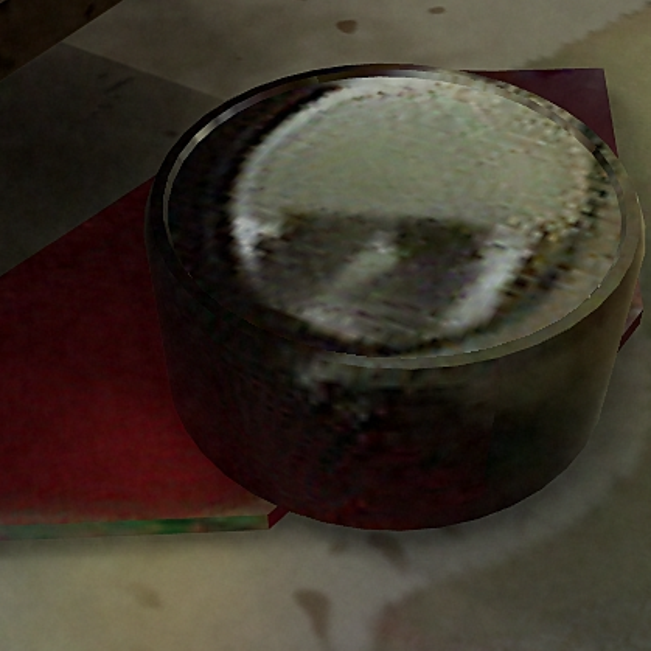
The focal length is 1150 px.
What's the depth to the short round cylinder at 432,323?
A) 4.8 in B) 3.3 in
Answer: A)
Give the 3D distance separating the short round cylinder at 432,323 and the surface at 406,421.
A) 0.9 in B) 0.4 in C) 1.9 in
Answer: B)
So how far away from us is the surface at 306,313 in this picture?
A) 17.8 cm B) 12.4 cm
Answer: B)
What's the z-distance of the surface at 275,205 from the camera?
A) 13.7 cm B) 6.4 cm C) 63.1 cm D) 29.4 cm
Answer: A)
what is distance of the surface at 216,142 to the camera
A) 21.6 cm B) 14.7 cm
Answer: B)
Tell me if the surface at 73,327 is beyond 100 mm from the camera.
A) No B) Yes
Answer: B)
